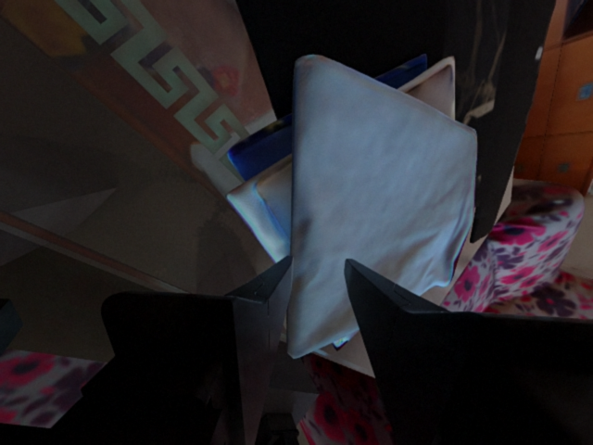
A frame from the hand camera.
Need depth of the spot at pixel x=252, y=135 from the camera.
roughly 130 mm
Does the camera see the spot at pixel x=15, y=248 from a shorter distance than the spot at pixel x=296, y=38?
no
Give me the depth of the spot at pixel x=303, y=164.
roughly 117 mm
From the camera's point of view, which is nearer: the spot at pixel x=370, y=321 or the spot at pixel x=460, y=149?
the spot at pixel x=370, y=321
